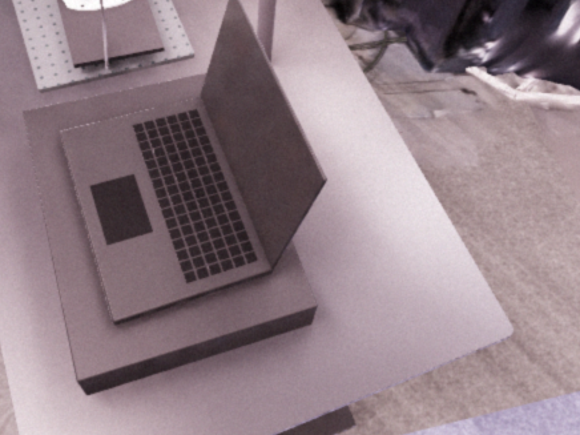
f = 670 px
depth of the laptop at x=233, y=184
Report lengths in meters. Number only.
1.1
How far away does the point at x=349, y=389 sit from the point where this was shot? Report lengths in meters. Number only.
1.0
Do you think the point at x=452, y=60 or the point at x=80, y=419 is closer to the camera?
point at x=80, y=419
Which sits in front relative to the camera, the point at x=131, y=266 or the point at x=492, y=85?
point at x=131, y=266
Range to the point at x=552, y=385? Report lengths in meters. Number only.
1.8
